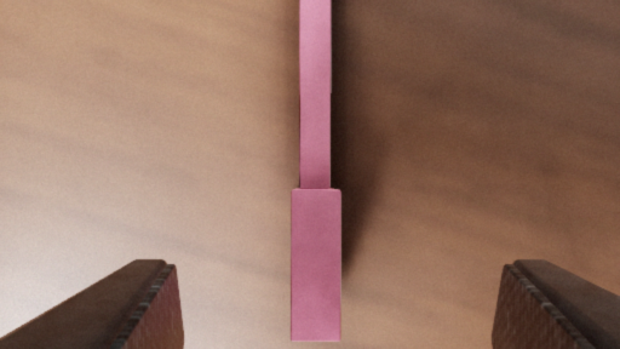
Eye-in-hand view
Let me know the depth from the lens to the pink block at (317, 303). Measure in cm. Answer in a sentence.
From the viewpoint of this photo, the pink block at (317, 303) is 11.1 cm away.
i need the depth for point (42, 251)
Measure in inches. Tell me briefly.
The camera is separated from point (42, 251) by 5.7 in.
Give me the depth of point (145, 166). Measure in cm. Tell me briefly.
Point (145, 166) lies at roughly 14.3 cm from the camera.
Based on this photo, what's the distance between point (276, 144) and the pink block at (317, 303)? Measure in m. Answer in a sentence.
The Euclidean distance from point (276, 144) to the pink block at (317, 303) measures 0.042 m.
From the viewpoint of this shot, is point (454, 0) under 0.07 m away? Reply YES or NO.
NO
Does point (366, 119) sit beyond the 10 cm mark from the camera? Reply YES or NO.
YES
